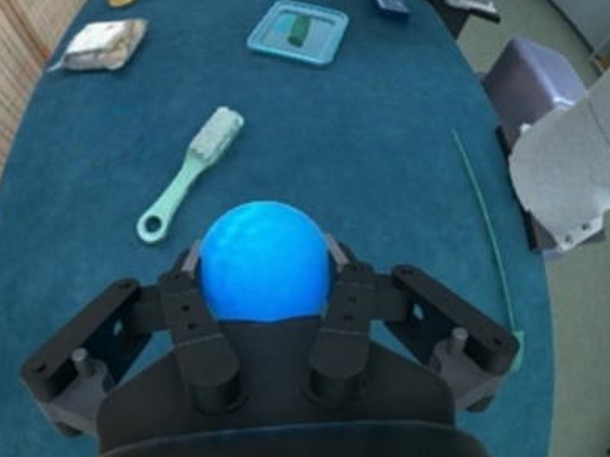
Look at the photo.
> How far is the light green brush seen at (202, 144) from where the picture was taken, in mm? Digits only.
275
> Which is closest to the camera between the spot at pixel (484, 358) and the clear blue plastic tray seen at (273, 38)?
spot at pixel (484, 358)
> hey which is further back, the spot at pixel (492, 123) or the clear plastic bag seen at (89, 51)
spot at pixel (492, 123)
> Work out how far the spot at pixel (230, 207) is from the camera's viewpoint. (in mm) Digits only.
281
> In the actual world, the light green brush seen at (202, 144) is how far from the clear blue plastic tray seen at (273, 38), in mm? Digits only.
208
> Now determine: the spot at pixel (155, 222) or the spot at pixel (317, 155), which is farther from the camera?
spot at pixel (317, 155)
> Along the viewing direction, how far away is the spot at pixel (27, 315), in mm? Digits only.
216
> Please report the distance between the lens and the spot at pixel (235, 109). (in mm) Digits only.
318
